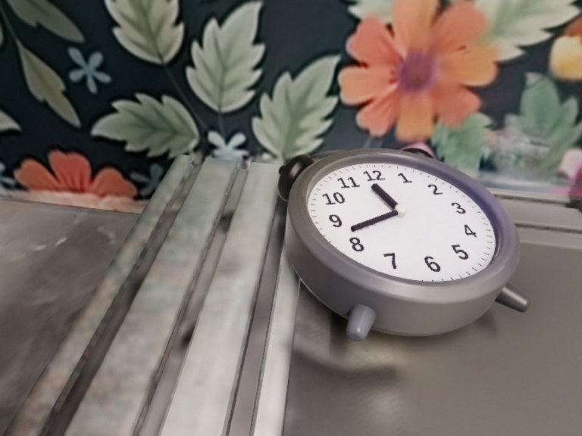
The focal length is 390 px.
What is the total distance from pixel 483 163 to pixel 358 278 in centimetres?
16.6

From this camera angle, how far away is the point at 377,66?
22.8 centimetres

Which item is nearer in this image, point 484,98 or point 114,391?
point 114,391

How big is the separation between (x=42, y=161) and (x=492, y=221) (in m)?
0.313

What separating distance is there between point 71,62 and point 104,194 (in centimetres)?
10.3

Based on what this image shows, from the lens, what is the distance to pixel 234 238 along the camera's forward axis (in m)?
0.199

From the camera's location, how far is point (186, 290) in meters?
0.173

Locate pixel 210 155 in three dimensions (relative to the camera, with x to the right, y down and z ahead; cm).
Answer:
(-5.8, -4.5, 28.1)

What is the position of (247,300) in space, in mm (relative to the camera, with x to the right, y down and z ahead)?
(-19, 36, 169)

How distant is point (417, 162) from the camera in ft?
0.683

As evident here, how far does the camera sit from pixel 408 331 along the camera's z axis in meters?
0.152

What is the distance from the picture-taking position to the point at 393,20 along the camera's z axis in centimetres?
21.2

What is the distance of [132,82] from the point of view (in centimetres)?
25.4

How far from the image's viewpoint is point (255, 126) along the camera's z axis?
26.2 cm

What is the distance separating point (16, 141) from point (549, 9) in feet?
1.168

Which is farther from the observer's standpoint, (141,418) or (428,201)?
(428,201)

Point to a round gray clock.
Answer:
(348,241)

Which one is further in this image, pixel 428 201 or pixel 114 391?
pixel 428 201
